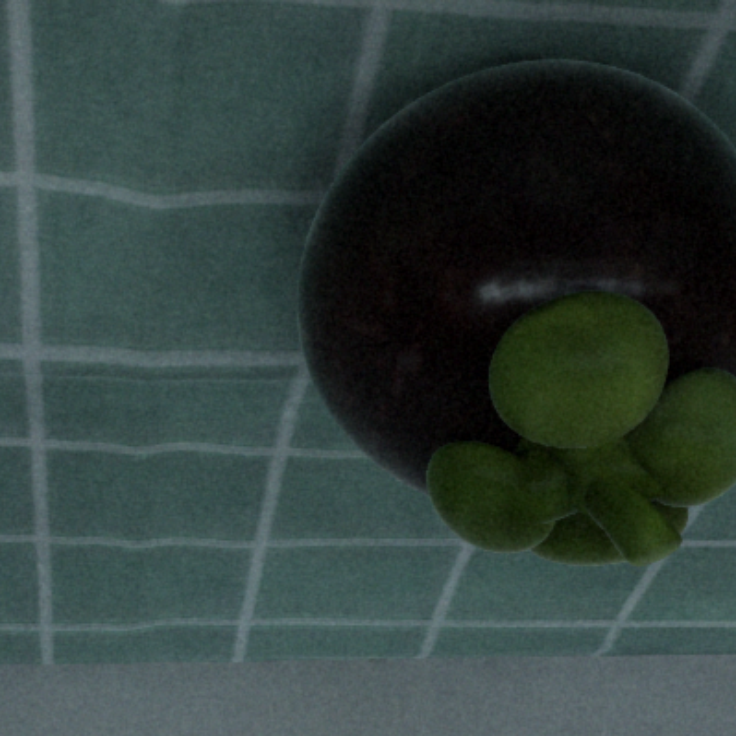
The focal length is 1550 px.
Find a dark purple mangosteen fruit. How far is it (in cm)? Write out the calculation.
Position in the image: (511, 318)
Edges: (507, 553), (560, 59)
Apparent span = sqrt((560 - 507)^2 + (553 - 59)^2) = 497 px
Real span ≈ 6.2 cm
Depth = focal length * real span / apparent span = 1550 * 6.2 / 497 = 19.3 cm
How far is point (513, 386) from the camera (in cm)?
18.0
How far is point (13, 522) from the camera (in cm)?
32.1
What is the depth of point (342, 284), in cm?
19.6
